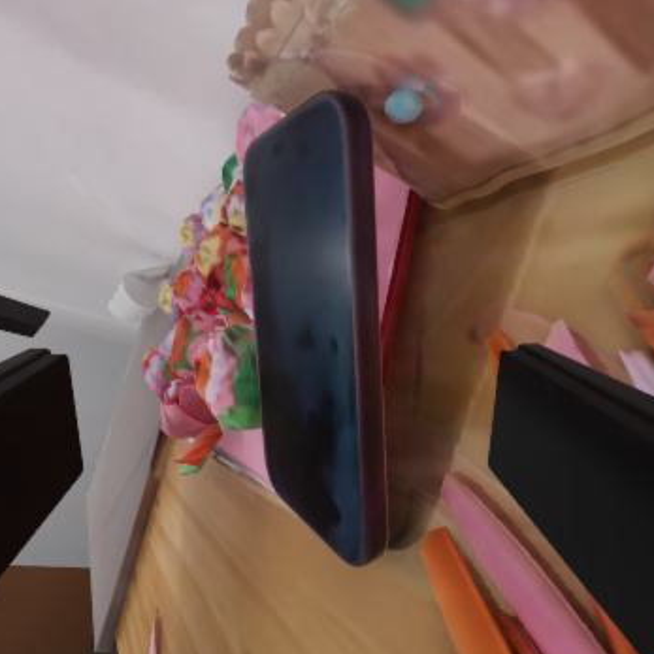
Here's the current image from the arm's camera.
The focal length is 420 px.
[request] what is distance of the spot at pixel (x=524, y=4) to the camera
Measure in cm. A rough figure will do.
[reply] ~9 centimetres
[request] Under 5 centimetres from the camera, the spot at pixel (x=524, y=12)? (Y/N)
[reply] N
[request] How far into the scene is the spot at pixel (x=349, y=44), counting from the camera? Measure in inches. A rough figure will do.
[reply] ~4 inches
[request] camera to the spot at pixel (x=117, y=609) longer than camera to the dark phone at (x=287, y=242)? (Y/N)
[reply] Y
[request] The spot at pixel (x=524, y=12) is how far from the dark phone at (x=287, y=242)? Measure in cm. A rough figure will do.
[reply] ~9 centimetres
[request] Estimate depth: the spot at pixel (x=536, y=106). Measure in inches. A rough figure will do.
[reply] ~5 inches
